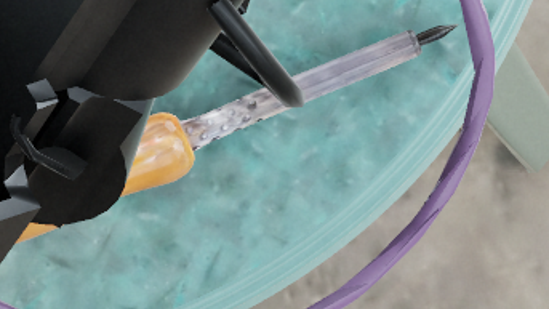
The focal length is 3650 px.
is point (474, 116) nearer to camera compared to point (504, 292)
Answer: yes
So is point (324, 66) further from the camera than 0.7 m, would you say?
Answer: yes
How far away from the viewer does point (172, 63) sit? Tell me briefly.
Answer: The depth is 0.99 m.
What depth would a depth sensor at the camera report for point (530, 32)? Tell me briefly.
Answer: Maybe 1.73 m.
